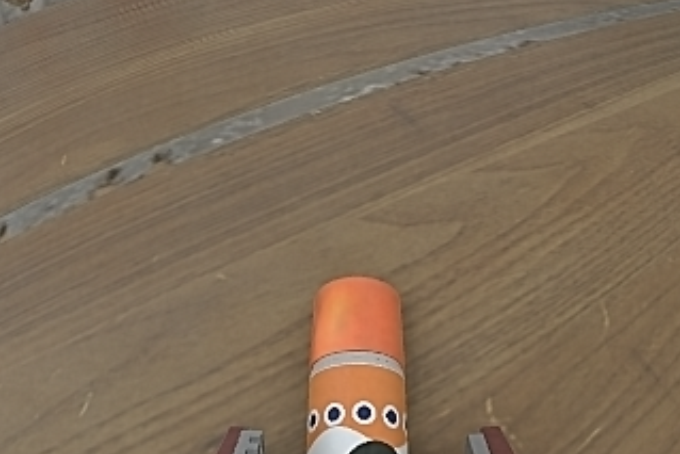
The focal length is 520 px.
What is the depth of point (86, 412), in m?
0.149
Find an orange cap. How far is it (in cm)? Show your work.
Position in the image: (342, 307)
Edge pixels: (313, 323), (402, 325)
Size in pixels = sqrt((402 - 313)^2 + (325 - 323)^2) = 89 px
Actual size ≈ 2.6 cm
Distance from the camera = focal length * actual size / size in pixels = 520 * 2.6 / 89 = 15.2 cm
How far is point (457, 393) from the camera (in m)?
0.157
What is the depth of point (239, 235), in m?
0.196
